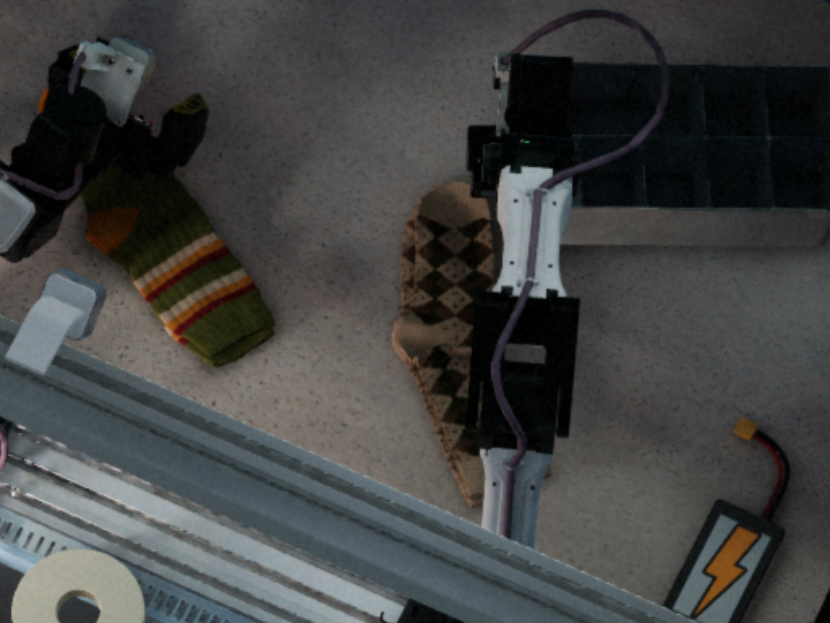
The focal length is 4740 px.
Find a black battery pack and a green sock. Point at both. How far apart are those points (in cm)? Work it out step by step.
Black battery pack: at (718, 573), depth ≈ 439.6 cm
Green sock: at (172, 258), depth ≈ 451.5 cm
Difference across the image ≈ 59.3 cm
Depth difference = 451.5 - 439.6 = 11.9 cm
Distance = sqrt(difference across the image^2 + depth difference^2) = sqrt(59.3^2 + 11.9^2) = 60.5 cm
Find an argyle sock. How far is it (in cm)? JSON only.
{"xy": [409, 283], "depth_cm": 451.2}
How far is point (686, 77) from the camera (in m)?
4.517
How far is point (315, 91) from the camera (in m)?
4.584
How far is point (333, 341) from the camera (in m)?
4.499
